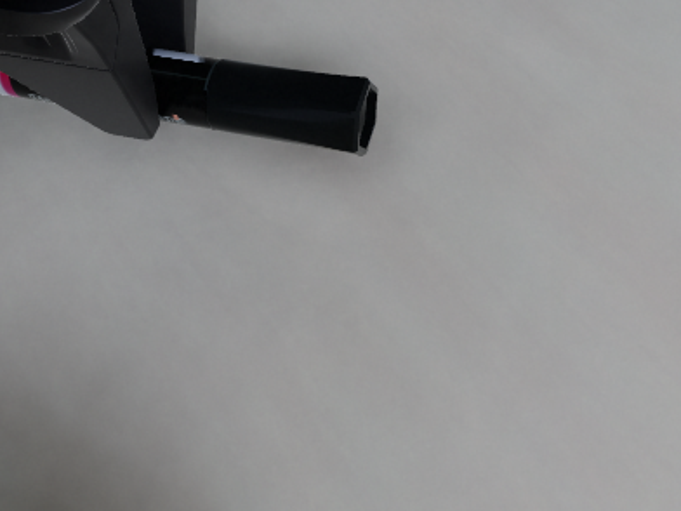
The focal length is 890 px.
- range to the point at 77,4: 11 centimetres.
- further back: the point at 96,28 or the point at 110,190: The point at 110,190.
- the point at 662,178 camera distance: 19 centimetres.
